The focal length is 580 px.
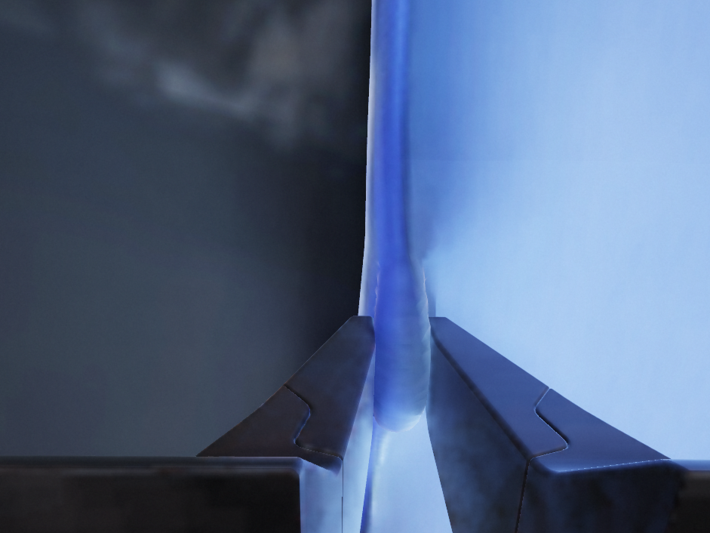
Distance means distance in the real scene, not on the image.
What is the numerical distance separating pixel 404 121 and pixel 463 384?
0.05 meters

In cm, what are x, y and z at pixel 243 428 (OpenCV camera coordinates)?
(-1.3, 1.8, 6.5)

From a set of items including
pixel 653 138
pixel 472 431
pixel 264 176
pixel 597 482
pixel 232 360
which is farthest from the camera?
pixel 232 360

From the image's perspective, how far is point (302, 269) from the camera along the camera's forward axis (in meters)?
0.15

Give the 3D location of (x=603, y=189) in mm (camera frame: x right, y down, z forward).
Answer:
(49, -15, 114)

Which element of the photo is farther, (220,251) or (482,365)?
(220,251)

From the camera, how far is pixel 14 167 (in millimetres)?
136

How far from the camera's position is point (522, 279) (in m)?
0.12

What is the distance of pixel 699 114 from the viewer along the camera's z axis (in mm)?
109

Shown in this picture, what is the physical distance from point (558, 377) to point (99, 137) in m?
0.12

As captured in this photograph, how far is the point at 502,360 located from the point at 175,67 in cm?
9.3

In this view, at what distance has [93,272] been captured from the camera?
0.15 m

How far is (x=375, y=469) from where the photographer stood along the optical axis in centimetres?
14.3

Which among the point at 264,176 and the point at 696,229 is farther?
the point at 264,176

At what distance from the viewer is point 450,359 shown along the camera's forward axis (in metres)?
0.09

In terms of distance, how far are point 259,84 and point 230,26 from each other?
1.3 centimetres

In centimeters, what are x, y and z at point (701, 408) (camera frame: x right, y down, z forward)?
(8.2, 3.3, 13.6)

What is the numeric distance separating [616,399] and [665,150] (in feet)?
0.19

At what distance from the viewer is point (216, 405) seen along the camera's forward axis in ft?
0.54

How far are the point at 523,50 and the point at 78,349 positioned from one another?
131mm

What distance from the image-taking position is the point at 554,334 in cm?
12.7

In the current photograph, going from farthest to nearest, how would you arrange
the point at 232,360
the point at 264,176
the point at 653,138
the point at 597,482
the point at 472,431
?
1. the point at 232,360
2. the point at 264,176
3. the point at 653,138
4. the point at 472,431
5. the point at 597,482

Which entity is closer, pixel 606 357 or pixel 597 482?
pixel 597 482
